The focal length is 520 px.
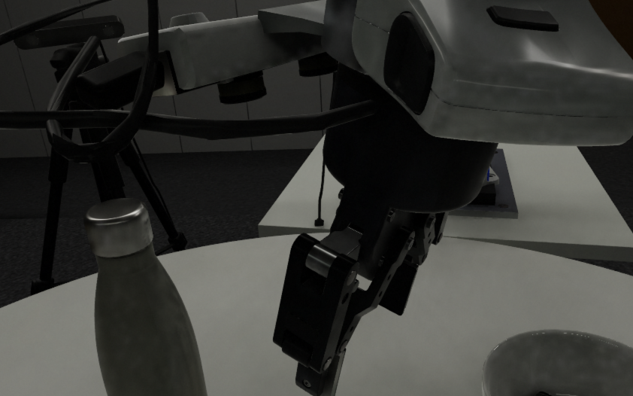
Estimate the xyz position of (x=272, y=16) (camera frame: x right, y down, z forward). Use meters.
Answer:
(-0.018, -0.074, 0.217)

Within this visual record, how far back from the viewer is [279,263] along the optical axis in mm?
761

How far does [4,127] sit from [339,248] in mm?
123

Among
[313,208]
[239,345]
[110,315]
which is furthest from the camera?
[313,208]

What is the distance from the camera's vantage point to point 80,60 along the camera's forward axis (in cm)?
19.2

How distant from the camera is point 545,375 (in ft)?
1.553

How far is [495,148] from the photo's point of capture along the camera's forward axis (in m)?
0.216

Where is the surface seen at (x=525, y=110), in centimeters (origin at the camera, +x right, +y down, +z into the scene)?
(5.5, -2.3, 13.7)

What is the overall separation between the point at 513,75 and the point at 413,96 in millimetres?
28

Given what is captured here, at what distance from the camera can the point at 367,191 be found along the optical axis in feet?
0.704

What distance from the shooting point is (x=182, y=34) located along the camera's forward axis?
0.614 ft

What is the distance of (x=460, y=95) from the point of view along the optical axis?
0.439ft

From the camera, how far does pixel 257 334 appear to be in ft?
2.005

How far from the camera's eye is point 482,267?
721 millimetres

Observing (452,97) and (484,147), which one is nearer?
(452,97)

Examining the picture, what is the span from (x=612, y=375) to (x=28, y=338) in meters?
0.632

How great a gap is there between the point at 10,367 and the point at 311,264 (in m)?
0.534

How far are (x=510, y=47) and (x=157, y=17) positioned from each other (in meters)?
0.102

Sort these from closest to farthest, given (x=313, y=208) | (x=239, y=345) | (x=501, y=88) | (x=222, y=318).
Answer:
1. (x=501, y=88)
2. (x=239, y=345)
3. (x=222, y=318)
4. (x=313, y=208)

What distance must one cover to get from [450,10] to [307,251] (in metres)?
0.101

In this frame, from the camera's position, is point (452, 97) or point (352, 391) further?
point (352, 391)

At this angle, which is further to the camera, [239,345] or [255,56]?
[239,345]

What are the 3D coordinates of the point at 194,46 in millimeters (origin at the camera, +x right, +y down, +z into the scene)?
(-44, -55, 191)
